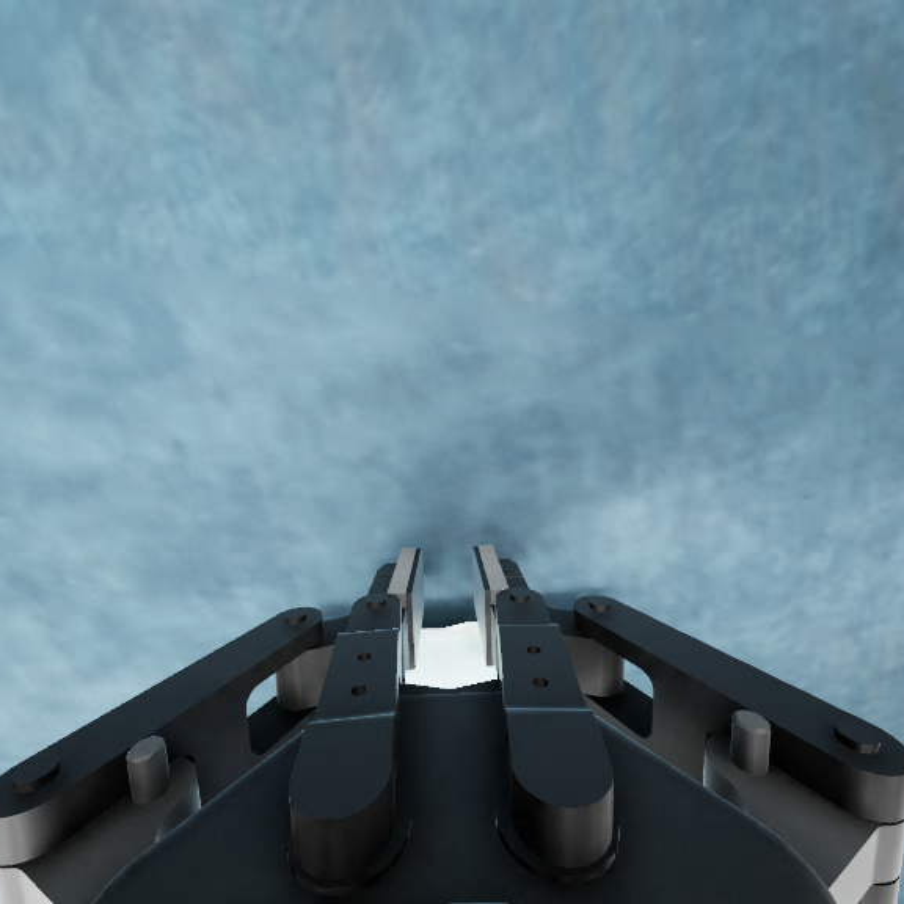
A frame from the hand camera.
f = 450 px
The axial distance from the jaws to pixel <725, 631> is 0.9in.
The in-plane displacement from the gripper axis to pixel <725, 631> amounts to 4.4in right and 1.3in down.
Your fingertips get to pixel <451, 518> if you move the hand 0.0in right, 0.8in up and 0.4in forward.
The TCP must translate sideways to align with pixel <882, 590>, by 6.8in right.
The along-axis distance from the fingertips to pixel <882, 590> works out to 0.9in.
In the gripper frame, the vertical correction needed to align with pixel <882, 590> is 0.6in down.
